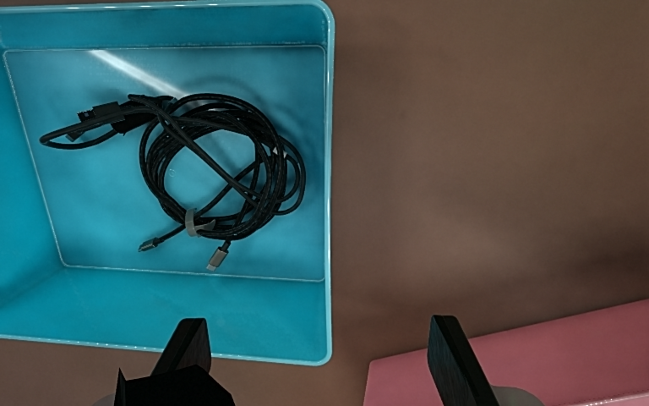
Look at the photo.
- distance from camera to the black cable at (139, 114): 11.5 inches.
- the point at (149, 340) z distance from camera: 10.8 inches.
- the point at (636, 41) ↔ the black cable at (139, 114) distance: 15.6 inches.
- range to the point at (209, 12): 7.5 inches.
- front-most of the point at (509, 271), the point at (527, 10): The point at (527, 10).
- measured distance the point at (149, 340) to the point at (100, 345): 1.5 inches.
- range to the point at (242, 89): 11.3 inches.
- distance the point at (242, 89) to the point at (509, 271): 11.6 inches.
